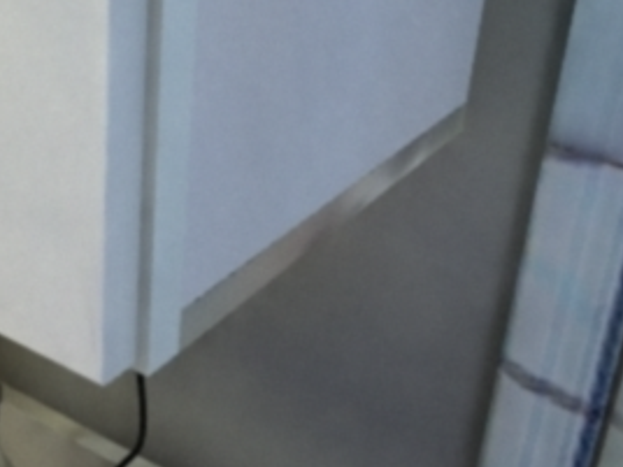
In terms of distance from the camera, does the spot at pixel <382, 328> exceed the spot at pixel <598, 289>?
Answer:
Yep.
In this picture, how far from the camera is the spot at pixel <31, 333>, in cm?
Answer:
36.3
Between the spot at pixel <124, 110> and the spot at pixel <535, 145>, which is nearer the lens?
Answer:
spot at pixel <124, 110>
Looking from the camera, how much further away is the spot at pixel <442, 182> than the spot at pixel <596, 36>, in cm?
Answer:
9.9
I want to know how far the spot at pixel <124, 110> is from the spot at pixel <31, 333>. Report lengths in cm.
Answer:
10.1
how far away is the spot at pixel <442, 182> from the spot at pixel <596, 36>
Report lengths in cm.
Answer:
13.9
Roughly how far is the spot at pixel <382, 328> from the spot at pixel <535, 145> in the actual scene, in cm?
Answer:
17.6
